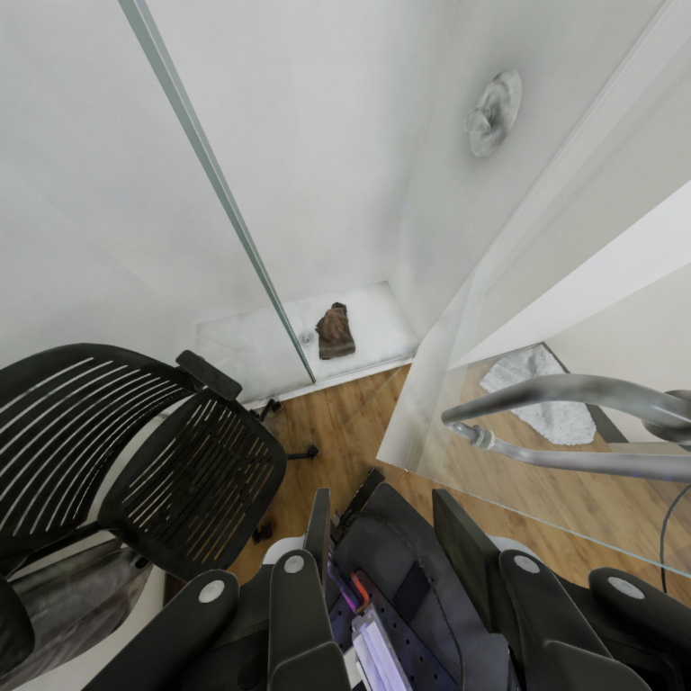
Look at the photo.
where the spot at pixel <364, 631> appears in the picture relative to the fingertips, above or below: Below.
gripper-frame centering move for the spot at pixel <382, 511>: Right by 5.8 centimetres, down by 21.0 centimetres.
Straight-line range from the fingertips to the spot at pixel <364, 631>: 41.4 centimetres.
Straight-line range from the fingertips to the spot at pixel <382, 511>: 40.6 centimetres.
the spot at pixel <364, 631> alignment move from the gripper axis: Right by 1.2 centimetres, down by 32.4 centimetres.
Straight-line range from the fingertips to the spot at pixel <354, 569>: 43.0 centimetres.
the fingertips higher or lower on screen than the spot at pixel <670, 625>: Higher.
